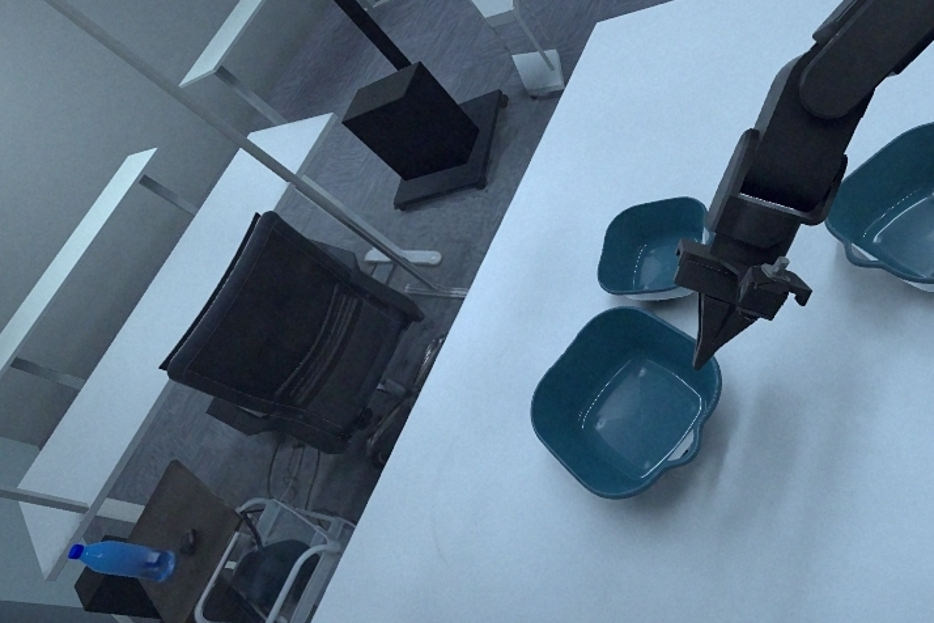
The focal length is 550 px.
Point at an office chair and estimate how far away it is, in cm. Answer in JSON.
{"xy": [259, 323], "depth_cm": 136.6}
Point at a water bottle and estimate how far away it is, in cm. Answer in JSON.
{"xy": [134, 566], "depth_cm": 134.5}
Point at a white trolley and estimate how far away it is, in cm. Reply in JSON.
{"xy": [185, 583], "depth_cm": 134.0}
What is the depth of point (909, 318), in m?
0.592
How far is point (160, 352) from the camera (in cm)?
181.0
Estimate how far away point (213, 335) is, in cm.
127.1
